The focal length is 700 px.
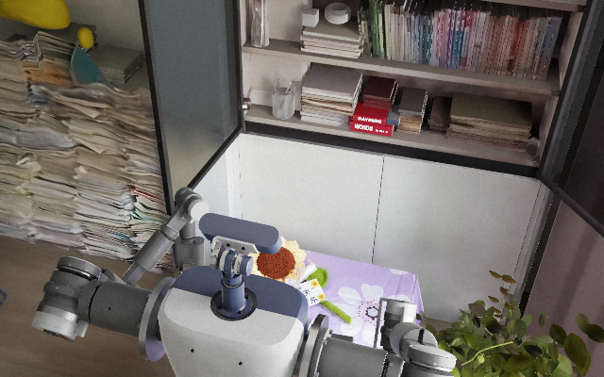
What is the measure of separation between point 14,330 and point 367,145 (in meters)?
1.609

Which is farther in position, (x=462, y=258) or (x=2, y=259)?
(x=2, y=259)

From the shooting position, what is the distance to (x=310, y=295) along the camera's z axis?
226.6 cm

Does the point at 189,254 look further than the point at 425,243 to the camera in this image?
No

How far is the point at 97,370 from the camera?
2.657 metres

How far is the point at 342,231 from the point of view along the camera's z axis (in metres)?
2.651

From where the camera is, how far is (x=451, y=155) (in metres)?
2.340

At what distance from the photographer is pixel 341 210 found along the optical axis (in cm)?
258.9

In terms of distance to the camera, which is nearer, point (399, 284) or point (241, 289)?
point (241, 289)

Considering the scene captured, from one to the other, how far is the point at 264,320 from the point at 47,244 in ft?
7.113

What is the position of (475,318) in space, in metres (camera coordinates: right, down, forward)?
(0.546, 0.409, 2.195)

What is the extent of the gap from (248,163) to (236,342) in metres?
1.337

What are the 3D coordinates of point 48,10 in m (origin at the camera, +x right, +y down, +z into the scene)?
(-0.922, -0.647, 2.535)

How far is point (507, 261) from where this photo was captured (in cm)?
253.7

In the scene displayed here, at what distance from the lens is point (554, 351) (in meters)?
2.156

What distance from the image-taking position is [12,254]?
3.140m

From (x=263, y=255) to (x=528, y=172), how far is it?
92.0cm
